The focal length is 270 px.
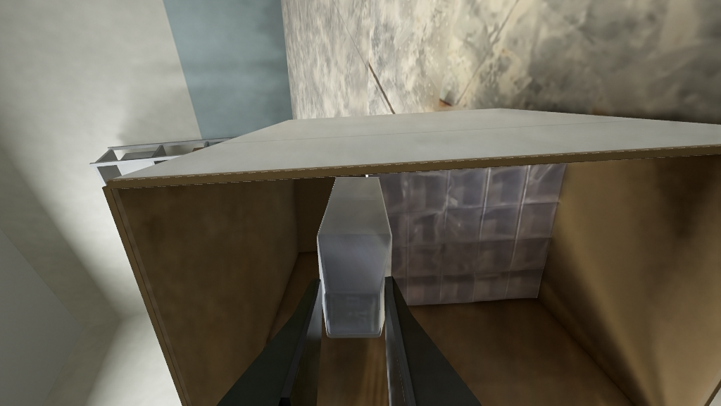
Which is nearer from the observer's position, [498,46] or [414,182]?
[414,182]

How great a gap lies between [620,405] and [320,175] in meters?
0.370

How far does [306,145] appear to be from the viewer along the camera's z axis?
0.197 m

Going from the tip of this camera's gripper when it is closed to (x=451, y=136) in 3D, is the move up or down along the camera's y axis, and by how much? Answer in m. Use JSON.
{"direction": "up", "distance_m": 0.101}

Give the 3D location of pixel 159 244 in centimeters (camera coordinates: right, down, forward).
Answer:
(-11.9, 2.4, 16.2)

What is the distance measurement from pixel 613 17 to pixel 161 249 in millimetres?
511

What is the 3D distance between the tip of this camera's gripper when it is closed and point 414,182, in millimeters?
211

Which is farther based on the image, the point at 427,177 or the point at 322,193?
the point at 322,193

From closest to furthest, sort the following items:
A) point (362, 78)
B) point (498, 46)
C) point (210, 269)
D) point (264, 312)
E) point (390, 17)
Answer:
1. point (210, 269)
2. point (264, 312)
3. point (498, 46)
4. point (390, 17)
5. point (362, 78)

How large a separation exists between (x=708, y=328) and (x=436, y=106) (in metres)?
0.569

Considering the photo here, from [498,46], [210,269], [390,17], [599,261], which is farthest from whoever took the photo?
[390,17]

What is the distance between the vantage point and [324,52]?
149.8cm

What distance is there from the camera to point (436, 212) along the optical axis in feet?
1.150

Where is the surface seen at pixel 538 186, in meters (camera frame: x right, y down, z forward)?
(0.222, -0.021, 0.342)

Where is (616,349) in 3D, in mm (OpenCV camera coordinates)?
(263, 151, 281)

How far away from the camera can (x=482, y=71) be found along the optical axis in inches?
20.28

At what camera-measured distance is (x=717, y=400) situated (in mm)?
294

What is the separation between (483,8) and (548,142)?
0.466m

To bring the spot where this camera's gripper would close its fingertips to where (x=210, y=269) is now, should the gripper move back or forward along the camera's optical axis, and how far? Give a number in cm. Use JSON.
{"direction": "forward", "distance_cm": 7.0}

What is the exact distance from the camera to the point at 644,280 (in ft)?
0.815

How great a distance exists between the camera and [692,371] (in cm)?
21.5

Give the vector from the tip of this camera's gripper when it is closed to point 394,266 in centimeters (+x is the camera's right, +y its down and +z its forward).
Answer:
(5.1, 3.8, 23.1)

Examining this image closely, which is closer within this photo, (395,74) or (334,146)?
(334,146)

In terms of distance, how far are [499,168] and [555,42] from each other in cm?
22.2

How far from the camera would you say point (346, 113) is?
1314mm

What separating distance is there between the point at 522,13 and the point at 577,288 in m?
0.410

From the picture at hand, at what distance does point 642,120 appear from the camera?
0.230 m
